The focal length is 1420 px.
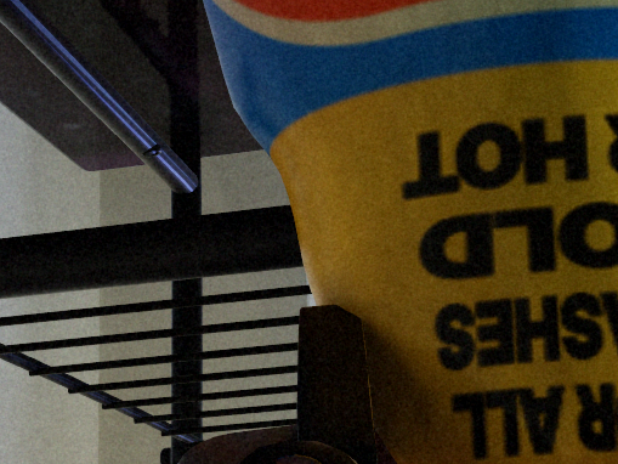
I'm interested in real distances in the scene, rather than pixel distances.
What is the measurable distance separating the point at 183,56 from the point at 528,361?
0.409 meters

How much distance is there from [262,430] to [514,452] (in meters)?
0.026

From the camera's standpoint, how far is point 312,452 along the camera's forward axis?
0.409ft

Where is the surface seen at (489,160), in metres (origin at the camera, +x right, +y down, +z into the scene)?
(0.019, -0.008, 0.151)

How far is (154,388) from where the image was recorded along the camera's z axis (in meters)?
1.376

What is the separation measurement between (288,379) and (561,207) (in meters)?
1.209

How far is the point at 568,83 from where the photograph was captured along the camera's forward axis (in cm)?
14.9

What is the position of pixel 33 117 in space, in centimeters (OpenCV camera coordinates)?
(-11.5, -4.8, 59.2)

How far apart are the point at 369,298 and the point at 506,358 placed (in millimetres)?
18

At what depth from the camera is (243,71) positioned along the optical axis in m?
0.172

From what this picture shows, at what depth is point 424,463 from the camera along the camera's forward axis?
0.506 ft

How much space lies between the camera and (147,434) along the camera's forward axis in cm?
136.5

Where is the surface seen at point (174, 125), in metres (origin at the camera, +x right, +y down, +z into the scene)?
(-0.058, -0.046, 0.608)

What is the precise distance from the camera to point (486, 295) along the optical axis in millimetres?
149

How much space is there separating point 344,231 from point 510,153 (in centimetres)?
2.2

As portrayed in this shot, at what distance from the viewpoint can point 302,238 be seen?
17.0cm

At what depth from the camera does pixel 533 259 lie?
0.485 feet
